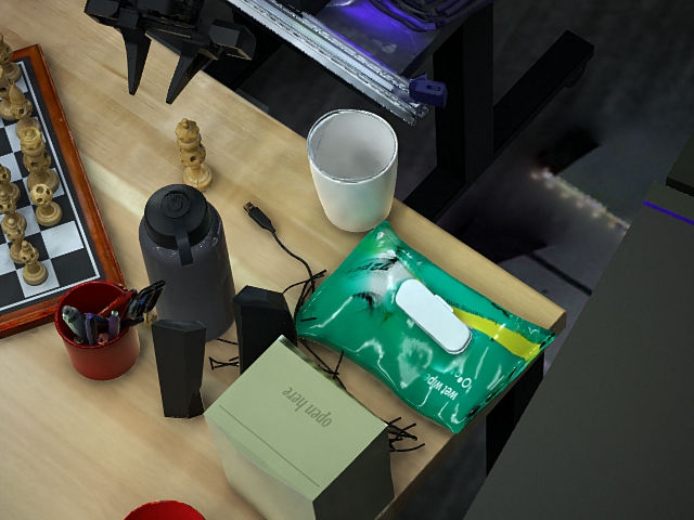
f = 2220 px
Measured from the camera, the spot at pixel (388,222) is 2.5 metres away.
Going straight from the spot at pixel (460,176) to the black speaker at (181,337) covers 1.4 metres.
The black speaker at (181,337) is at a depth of 2.3 metres.
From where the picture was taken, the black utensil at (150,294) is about 2.3 metres away.
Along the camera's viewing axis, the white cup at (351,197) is 2.4 metres out.
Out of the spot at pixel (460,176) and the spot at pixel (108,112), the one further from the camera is the spot at pixel (460,176).
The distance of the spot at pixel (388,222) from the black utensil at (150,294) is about 0.3 metres.
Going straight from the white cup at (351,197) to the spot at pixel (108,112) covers 0.4 metres.
